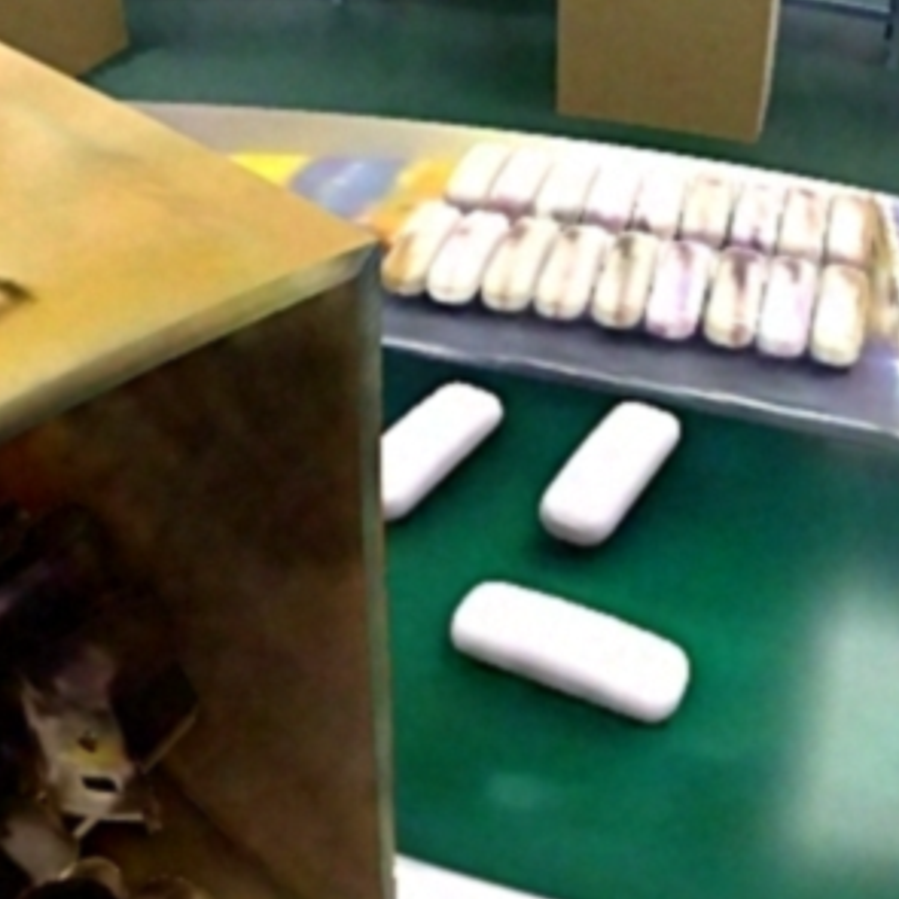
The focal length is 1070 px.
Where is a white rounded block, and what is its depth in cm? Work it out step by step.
Pixel: (595, 675)
Endpoints: (460, 606), (685, 691)
Size in pixels = √((685 - 460)² + (691 - 606)²) = 241 px
Physical size ≈ 9.9 cm
Depth = focal length × physical size / size in pixels = 1070 × 9.9 / 241 = 44.0 cm
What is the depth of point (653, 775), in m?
0.399
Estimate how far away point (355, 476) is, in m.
0.192
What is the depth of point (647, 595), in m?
0.467
